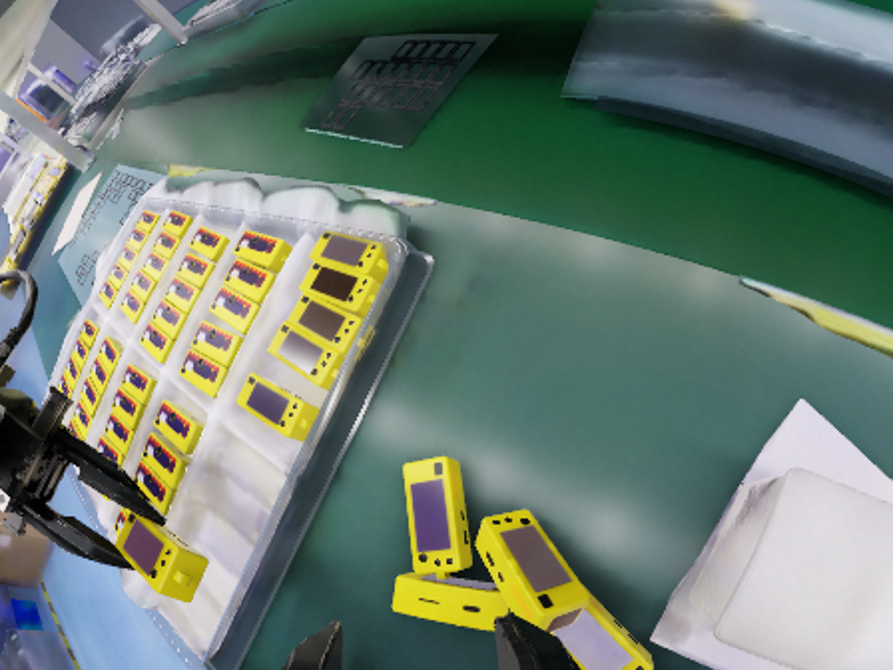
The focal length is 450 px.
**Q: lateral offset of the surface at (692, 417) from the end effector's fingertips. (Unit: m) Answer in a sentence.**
The left/right displacement of the surface at (692, 417) relative to the tool tip is 0.141 metres to the right.

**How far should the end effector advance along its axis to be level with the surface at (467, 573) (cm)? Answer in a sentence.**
The approach depth from the fingertips to the surface at (467, 573) is about 10.3 centimetres.

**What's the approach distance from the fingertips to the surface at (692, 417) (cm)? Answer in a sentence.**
The gripper's remaining advance to be level with the surface at (692, 417) is 8.9 centimetres.

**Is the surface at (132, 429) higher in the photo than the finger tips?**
Yes.

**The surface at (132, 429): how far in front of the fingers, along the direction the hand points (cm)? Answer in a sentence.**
The forward offset of the surface at (132, 429) from the gripper's fingertips along the gripper's axis is 25.6 centimetres.

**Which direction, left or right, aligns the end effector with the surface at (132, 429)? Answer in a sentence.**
Aligning the TCP with the surface at (132, 429) requires a shift to the left.

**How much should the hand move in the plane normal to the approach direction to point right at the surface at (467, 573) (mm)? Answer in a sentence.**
Aligning the claw with the surface at (467, 573) in the tool frame takes 30 millimetres to the right and 61 millimetres down.

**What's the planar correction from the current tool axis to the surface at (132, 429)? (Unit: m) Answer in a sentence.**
The in-plane displacement from the gripper axis to the surface at (132, 429) amounts to 0.254 metres to the left and 0.044 metres down.

